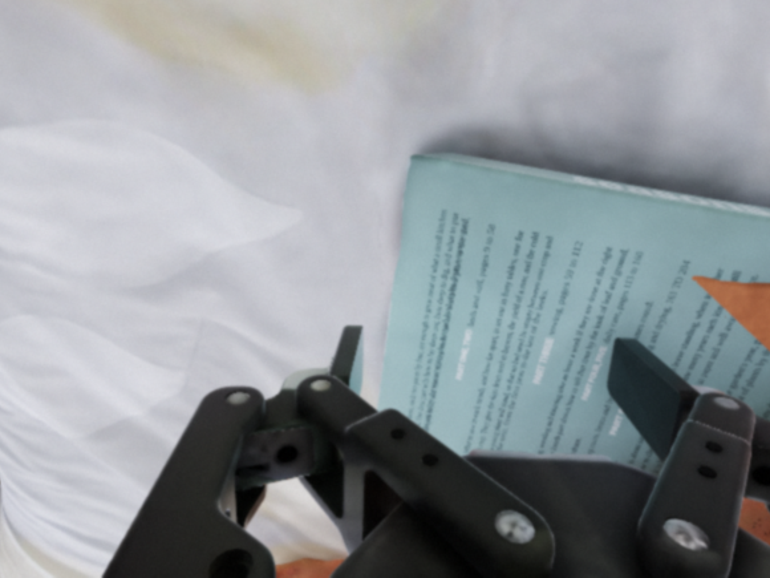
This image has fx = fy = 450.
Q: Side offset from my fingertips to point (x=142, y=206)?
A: Maybe 159 mm left.
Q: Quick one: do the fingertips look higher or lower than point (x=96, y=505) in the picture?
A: The fingertips are higher in the picture.
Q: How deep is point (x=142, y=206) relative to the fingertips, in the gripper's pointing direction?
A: Approximately 63 mm.
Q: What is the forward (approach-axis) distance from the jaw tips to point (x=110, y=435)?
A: Approximately 103 mm.
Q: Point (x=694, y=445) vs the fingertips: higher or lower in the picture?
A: Point (x=694, y=445) is lower in the picture.
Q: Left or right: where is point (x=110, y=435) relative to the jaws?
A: Left, no doubt.
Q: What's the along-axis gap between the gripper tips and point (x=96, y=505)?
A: Approximately 139 mm.
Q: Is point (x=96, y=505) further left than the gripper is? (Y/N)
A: Y
